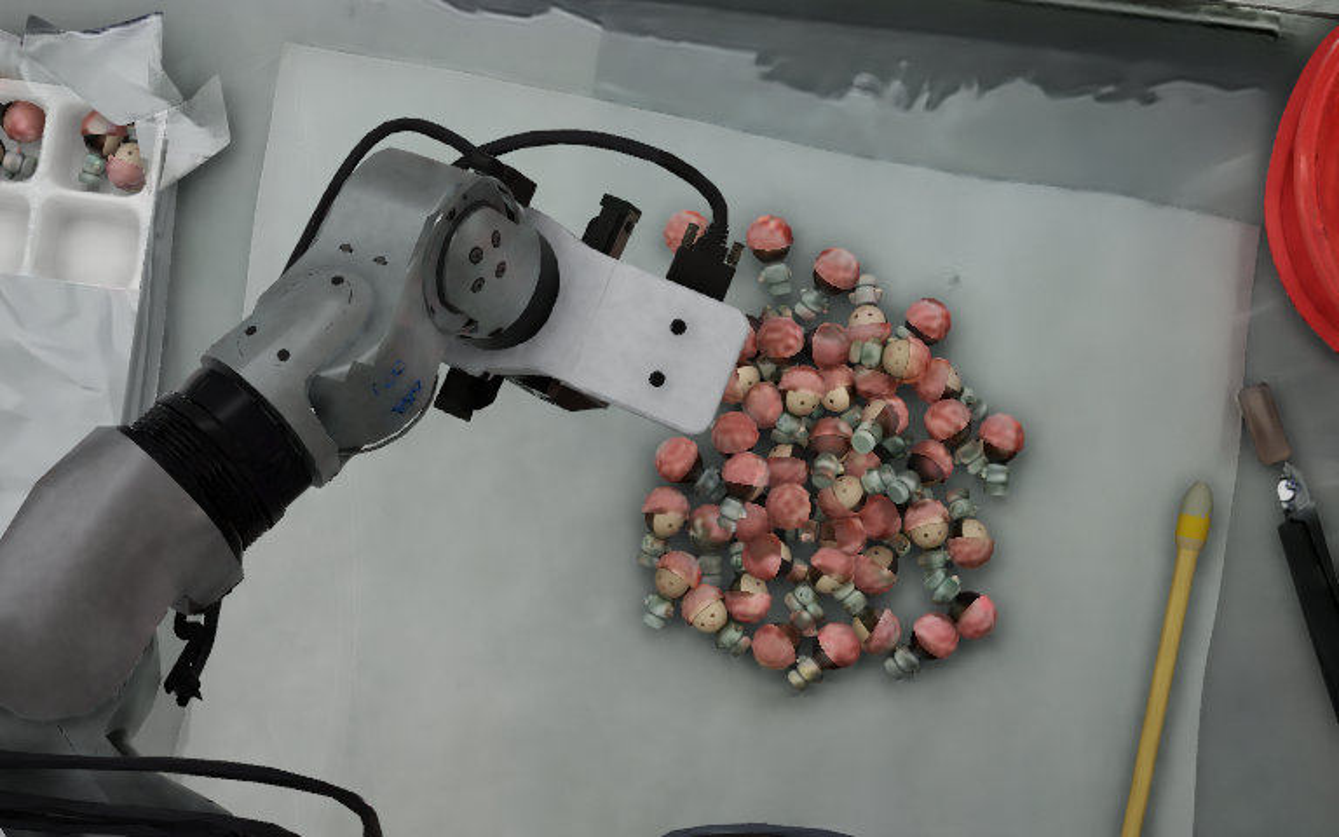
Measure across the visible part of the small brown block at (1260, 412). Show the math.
Physical size ≈ 3.3 cm
Endpoints: (1251, 385), (1276, 461)
Size in pixels = √((1276 − 1251)² + (461 − 385)²) = 80 px
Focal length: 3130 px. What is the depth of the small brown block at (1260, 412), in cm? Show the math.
Distance from the camera = focal length × physical size / size in pixels = 3130 × 3.3 / 80 = 129.1 cm
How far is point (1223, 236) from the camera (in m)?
1.30
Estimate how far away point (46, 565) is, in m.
1.00
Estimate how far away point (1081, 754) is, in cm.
127.4
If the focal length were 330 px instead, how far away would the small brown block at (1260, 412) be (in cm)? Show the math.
Distance from the camera = focal length × physical size / size in pixels = 330 × 3.3 / 80 = 13.6 cm
